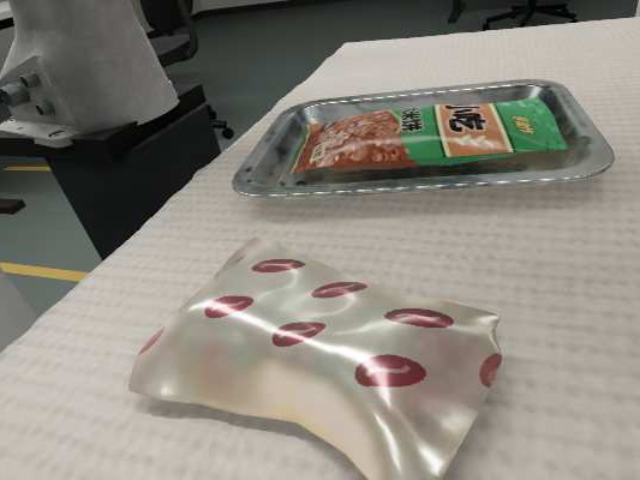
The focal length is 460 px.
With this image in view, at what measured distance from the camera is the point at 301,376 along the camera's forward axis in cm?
17.8

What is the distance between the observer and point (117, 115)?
0.510 m

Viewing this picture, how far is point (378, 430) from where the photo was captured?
0.155 metres

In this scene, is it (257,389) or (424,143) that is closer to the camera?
(257,389)

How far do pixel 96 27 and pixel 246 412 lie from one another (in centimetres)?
44.4

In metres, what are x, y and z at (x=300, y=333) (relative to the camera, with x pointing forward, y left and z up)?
(0.183, 0.007, -0.037)

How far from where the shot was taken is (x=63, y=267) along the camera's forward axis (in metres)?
1.680

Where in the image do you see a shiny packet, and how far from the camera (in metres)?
(405, 403), 0.159 metres

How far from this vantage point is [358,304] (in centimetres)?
19.3

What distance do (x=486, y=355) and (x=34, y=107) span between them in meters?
0.561

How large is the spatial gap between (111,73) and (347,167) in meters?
0.300

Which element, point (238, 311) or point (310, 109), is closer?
point (238, 311)

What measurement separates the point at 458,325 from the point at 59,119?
1.660ft

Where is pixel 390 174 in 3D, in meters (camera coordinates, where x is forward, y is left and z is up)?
(0.356, -0.055, 0.050)

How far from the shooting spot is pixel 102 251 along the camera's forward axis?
0.639m

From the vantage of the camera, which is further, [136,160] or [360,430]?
[136,160]

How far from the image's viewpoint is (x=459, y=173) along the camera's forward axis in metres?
0.339

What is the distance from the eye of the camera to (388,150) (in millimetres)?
344

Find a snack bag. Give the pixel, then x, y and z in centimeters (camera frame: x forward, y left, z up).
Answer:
[345,138], at (36.1, -2.0, 7.9)
